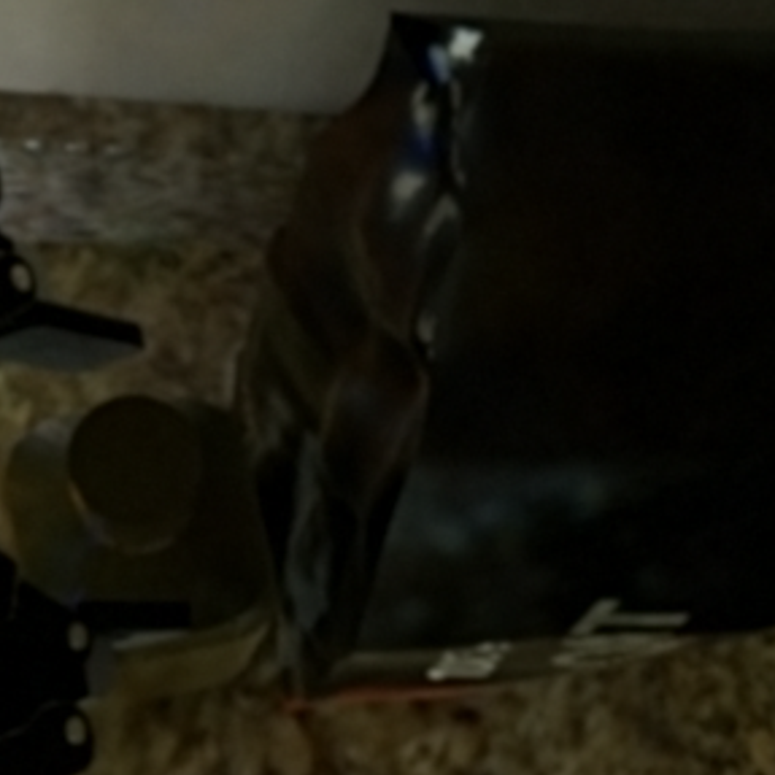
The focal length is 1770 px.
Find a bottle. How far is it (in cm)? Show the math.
Position in the image: (144, 487)
Edges: (135, 394), (135, 542)
Size in the image = 542 - 394 = 148 px
True size ~ 3.7 cm
Distance from the camera = focal length * true size / size in the image = 1770 * 3.7 / 148 = 44.2 cm
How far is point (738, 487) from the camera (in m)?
0.545
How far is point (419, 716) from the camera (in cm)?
73.9
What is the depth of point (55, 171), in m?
0.654
